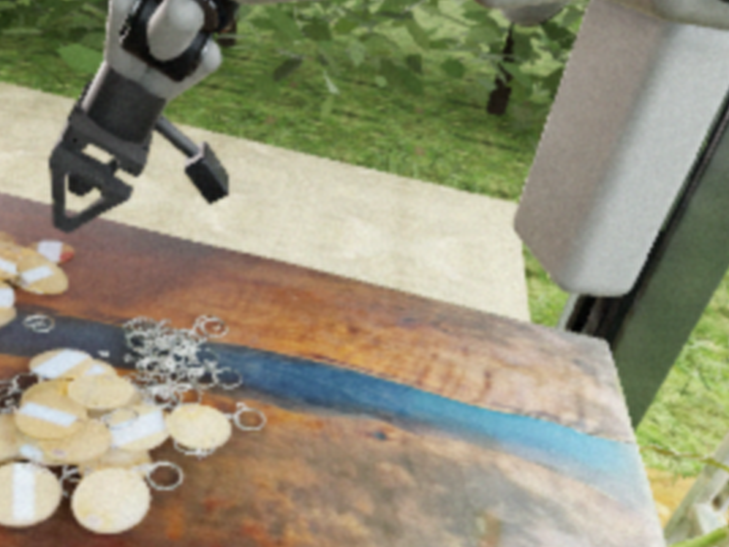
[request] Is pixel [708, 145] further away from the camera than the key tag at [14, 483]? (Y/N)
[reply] Y.
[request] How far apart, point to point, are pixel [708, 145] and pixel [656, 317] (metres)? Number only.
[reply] 0.210
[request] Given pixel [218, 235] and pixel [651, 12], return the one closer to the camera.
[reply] pixel [651, 12]
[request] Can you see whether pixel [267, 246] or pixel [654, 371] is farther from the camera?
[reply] pixel [267, 246]
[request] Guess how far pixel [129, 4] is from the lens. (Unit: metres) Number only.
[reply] 0.494
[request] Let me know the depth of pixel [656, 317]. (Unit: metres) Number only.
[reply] 0.821
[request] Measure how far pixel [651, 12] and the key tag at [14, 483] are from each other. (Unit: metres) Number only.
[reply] 0.632
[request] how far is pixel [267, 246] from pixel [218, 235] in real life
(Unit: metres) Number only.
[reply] 0.184
